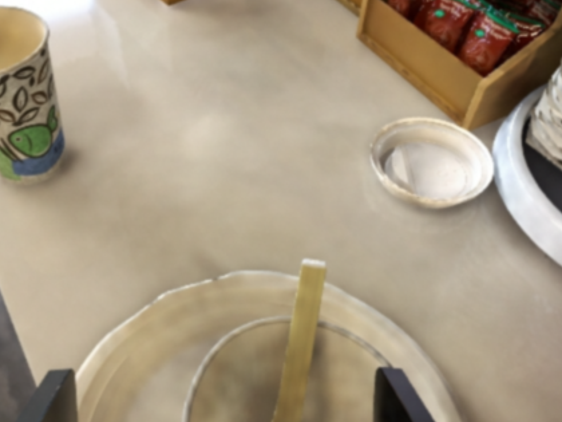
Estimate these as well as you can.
**how far is the white lid at column 415, row 173 from the spot at column 240, row 361 in real life
Round it. Say it as you would aloud.**
Twenty-six centimetres.

**I'd like the distance from the camera to the white lid at column 415, row 173. Round it. Say it as you would aloud.**
Forty-five centimetres.

**Which is farther away in this picture, the spot at column 240, row 361 or the spot at column 442, row 28?**
The spot at column 442, row 28.

**Who's closer to the camera, the spot at column 196, row 417 or the spot at column 173, row 338?**
The spot at column 196, row 417.

**The spot at column 349, row 343 is how far from the camera? Round it. Say it as you would aloud.**
Twenty-three centimetres.

**What's the camera's distance to the spot at column 105, row 363? Round it. Say it as you would aloud.**
Thirty-one centimetres.

**Give the depth of the spot at column 301, row 399 relative to the camera. Round it. Say it as you would aloud.**
Twenty-four centimetres.

